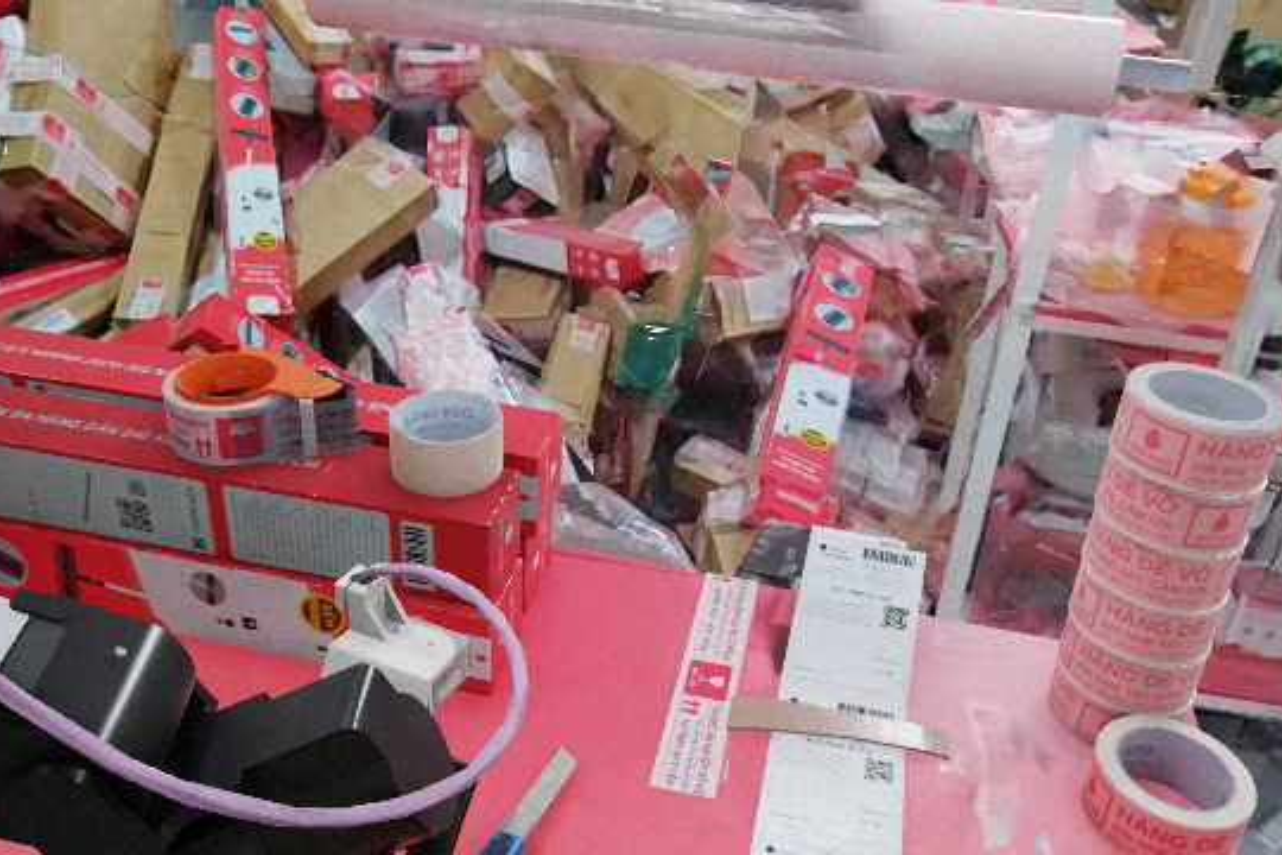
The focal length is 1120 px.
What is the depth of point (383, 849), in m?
0.429
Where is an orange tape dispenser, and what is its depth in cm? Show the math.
Position in the image: (257, 395)
Opposite edges: (166, 410), (355, 390)
Size in pixels = sqrt((355 - 166)^2 + (410 - 390)^2) = 190 px
Actual size ≈ 13.9 cm
Distance = focal length * actual size / size in pixels = 1120 * 13.9 / 190 = 81.9 cm
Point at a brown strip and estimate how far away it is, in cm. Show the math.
Position in the image: (841, 727)
Opposite edges: (729, 711), (949, 741)
Size in pixels = sqrt((949 - 729)^2 + (741 - 711)^2) = 222 px
Actual size ≈ 17.2 cm
Distance = focal length * actual size / size in pixels = 1120 * 17.2 / 222 = 86.8 cm
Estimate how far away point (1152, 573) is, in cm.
77.7
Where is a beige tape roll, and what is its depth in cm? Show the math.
Position in the image: (430, 459)
Opposite edges: (389, 442), (502, 442)
Size in pixels = 502 - 389 = 113 px
Actual size ≈ 8.4 cm
Distance = focal length * actual size / size in pixels = 1120 * 8.4 / 113 = 83.3 cm
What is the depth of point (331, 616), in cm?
87.3
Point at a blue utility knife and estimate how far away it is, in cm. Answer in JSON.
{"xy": [521, 820], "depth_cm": 76.0}
